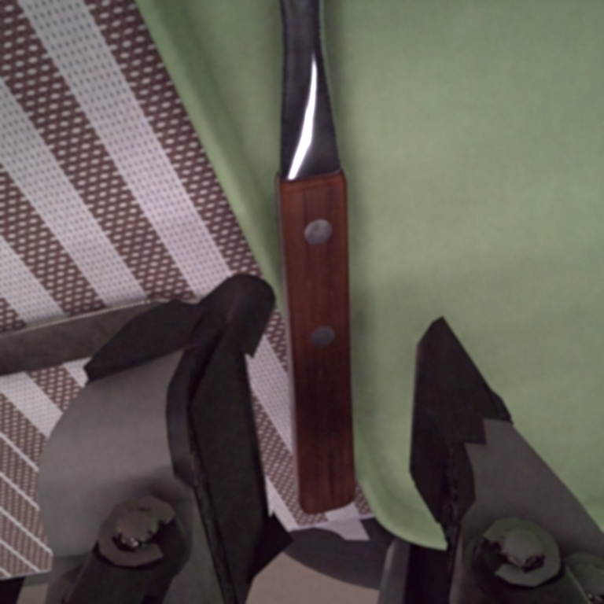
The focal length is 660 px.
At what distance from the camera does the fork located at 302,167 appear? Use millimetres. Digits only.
121
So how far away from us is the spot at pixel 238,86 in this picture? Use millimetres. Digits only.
123
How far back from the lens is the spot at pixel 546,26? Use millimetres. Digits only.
116
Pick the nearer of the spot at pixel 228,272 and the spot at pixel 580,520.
spot at pixel 580,520
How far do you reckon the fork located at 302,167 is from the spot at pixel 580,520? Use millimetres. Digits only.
73
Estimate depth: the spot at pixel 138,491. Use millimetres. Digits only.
84
